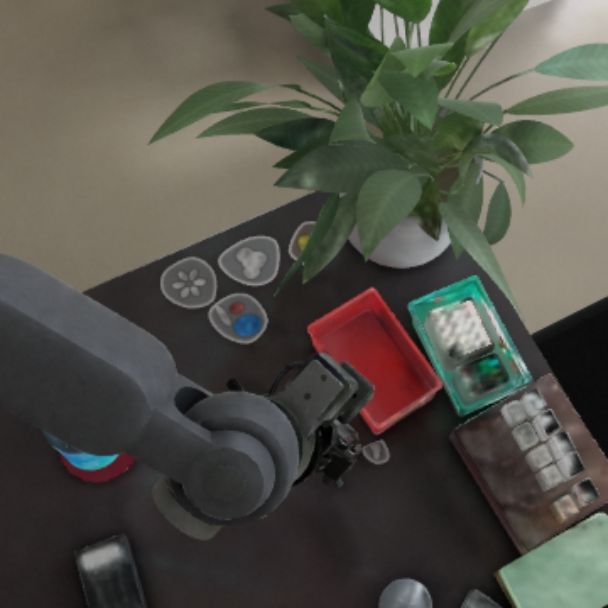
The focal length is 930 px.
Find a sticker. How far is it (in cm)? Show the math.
Location: (193, 291)
Edges: (160, 282), (215, 282)
Size in the image = 215 - 160 = 55 px
Physical size ~ 6.5 cm
Depth = focal length * physical size / size in the image = 930 * 6.5 / 55 = 109.9 cm
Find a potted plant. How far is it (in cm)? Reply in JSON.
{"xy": [384, 190], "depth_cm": 82.3}
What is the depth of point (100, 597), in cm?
97.0
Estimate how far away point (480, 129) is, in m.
0.930
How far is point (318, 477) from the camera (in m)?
1.052
